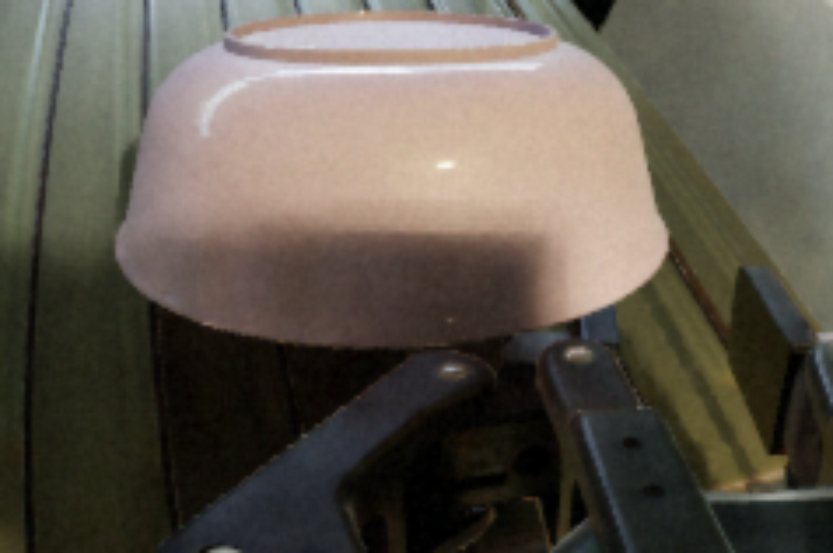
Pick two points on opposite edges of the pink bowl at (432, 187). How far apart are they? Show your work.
Physical span ≈ 9.4 cm
Edge pixels: (133, 180), (651, 180)
Span in the image = 651 - 133 = 518 px
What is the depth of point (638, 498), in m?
0.084
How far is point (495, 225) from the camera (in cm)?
13.0
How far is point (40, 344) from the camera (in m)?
0.157
